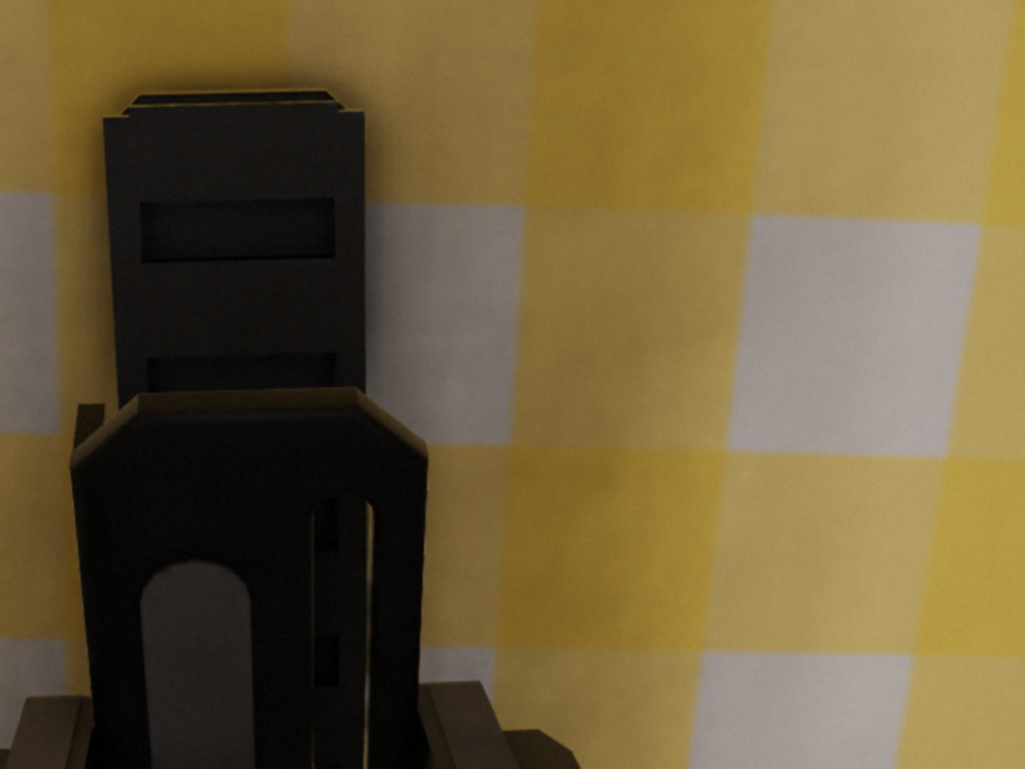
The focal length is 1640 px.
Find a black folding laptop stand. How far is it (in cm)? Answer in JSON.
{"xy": [253, 347], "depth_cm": 18.7}
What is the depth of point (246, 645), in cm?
13.8
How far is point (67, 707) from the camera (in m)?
0.15
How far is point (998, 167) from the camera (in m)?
0.19
